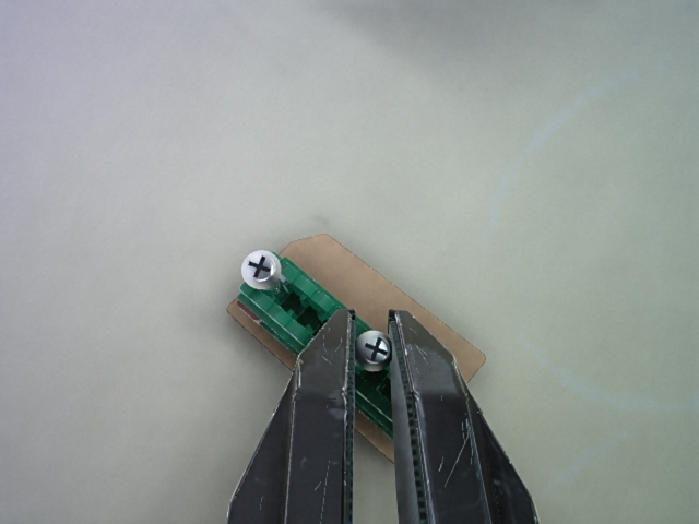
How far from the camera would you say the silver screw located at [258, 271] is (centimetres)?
10.1

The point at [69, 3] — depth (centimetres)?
15.3

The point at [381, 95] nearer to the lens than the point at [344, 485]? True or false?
False.

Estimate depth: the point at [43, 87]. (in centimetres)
14.7

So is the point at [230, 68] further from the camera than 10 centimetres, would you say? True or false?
True.

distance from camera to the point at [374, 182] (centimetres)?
14.1

